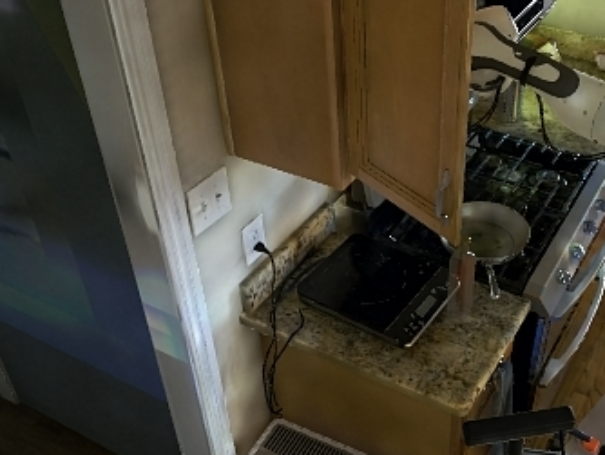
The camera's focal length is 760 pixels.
[request] Out of the induction cooker @ (346, 294) and the surface at (564, 20), which is closer in? Tell me briefly.
[reply] Looks like the induction cooker @ (346, 294).
[request] is the surface at (124, 434) further away than 1.3 m from cam
True or false?
[reply] True.
[request] Could you check which is nearer to the camera, the surface at (267, 309) or the surface at (337, 135)? Answer in a sentence.
[reply] It's the surface at (337, 135).
[request] Give the depth of the surface at (558, 138) relative to the camera. A rough figure will do. Answer in a sentence.
[reply] The surface at (558, 138) sits about 2.7 m away.
[request] Quick one: depth of the surface at (232, 229)? A rough figure will do. Answer in a sentence.
[reply] I'd estimate 1.9 m.
[request] how far away is the surface at (127, 84) from the camera in this shot
A rough figure will do. Tell me briefly.
[reply] Around 1.5 m.
[request] How far apart are the surface at (337, 135) and the induction cooker @ (346, 294) in real space, point to point? A rough figure will do. Answer in a sentence.
[reply] I'd say 0.6 m.
[request] how far is it the surface at (127, 84) to the surface at (124, 434)
A rough figure will do. Tell me briefly.
[reply] Roughly 1.6 m in a straight line.
